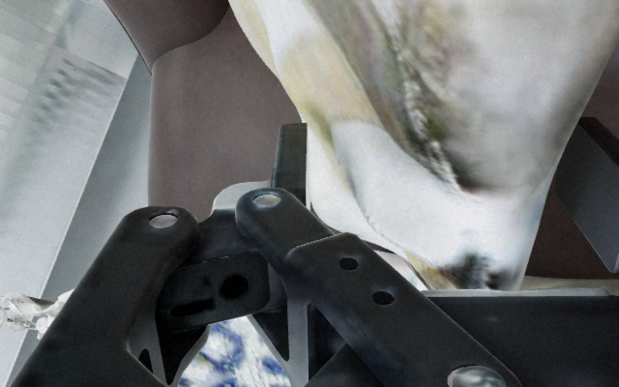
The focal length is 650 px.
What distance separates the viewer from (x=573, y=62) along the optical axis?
0.310 ft

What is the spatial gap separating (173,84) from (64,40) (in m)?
0.244

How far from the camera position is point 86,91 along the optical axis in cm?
74.3

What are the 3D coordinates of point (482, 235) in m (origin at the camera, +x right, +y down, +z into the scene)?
(0.040, 0.010, 0.150)

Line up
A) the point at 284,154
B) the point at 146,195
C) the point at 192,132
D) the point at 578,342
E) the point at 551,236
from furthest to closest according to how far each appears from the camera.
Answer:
1. the point at 146,195
2. the point at 192,132
3. the point at 551,236
4. the point at 284,154
5. the point at 578,342

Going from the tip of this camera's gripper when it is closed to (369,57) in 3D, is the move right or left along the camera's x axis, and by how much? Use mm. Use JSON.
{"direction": "left", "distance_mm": 21}

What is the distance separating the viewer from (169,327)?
11.9 centimetres

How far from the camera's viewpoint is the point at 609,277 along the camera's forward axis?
0.451 m

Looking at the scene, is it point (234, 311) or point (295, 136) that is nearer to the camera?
point (234, 311)

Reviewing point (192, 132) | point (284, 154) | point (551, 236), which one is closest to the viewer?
point (284, 154)

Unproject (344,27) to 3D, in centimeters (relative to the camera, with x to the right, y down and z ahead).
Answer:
(0.6, -2.9, 11.3)

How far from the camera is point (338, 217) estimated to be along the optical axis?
0.199 m

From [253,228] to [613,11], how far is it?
6.5 centimetres

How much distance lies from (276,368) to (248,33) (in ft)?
0.765

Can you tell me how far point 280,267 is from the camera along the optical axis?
0.105 meters

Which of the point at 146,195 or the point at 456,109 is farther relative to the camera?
the point at 146,195

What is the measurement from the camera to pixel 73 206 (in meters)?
0.705

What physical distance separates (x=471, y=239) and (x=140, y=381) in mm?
94

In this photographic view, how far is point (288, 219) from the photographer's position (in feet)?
0.373

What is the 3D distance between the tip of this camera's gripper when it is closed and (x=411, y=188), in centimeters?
3.2

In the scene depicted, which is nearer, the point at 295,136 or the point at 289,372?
the point at 289,372

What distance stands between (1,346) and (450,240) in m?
0.605

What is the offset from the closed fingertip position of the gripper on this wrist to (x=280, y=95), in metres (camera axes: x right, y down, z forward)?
(-0.055, -0.066, 0.348)

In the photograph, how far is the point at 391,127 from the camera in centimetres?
12.3

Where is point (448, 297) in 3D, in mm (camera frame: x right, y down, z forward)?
(21, 16, 99)

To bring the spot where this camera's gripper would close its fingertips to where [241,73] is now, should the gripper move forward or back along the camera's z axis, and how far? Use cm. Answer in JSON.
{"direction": "forward", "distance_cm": 37.0}
